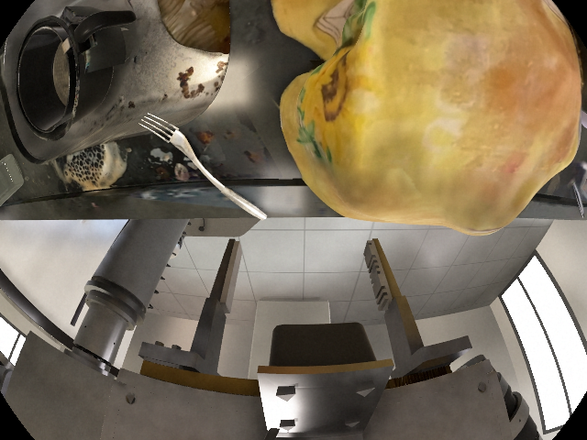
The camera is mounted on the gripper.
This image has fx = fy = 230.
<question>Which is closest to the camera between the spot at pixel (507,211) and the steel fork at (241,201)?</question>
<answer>The spot at pixel (507,211), by the look of it.</answer>
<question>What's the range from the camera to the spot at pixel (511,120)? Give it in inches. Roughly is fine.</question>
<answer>The spot at pixel (511,120) sits about 4 in away.</answer>
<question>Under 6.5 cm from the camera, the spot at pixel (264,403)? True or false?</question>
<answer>True</answer>
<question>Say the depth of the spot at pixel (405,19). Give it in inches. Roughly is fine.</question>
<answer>Roughly 3 in.</answer>
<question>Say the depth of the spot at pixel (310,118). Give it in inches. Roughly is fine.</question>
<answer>7 in or so.</answer>
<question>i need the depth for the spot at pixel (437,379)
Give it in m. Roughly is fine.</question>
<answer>Approximately 0.06 m.</answer>
